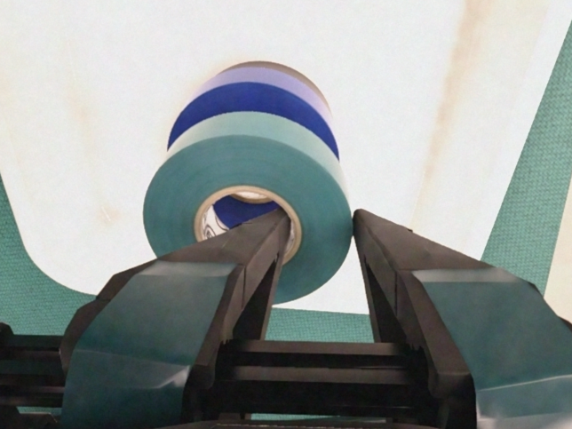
How far is the teal tape at (188,179) from where the picture was taken (meters)? Reply in plain English.
0.150 metres or so.
Is the distance from the camera to the spot at pixel (262,390) smaller than the distance from the camera to the spot at pixel (508,91)? (yes/no)
yes
Camera-wise, the spot at pixel (27,401) or the spot at pixel (261,148), which is closer? Reply in plain English.
It looks like the spot at pixel (27,401) is nearer.
I need the depth offset of the spot at pixel (67,266) relative to the spot at pixel (180,161), please. (Unit: meters) Reply in plain English.
Estimated 0.097 metres.
I want to know how far the spot at pixel (313,246) is from the camera. (Unit: meters) Reply in plain English.
Approximately 0.163 metres.
How far is the teal tape at (188,179) to the spot at pixel (67,266) (meters)? Reply in plain English.
Straight line: 0.130 metres.
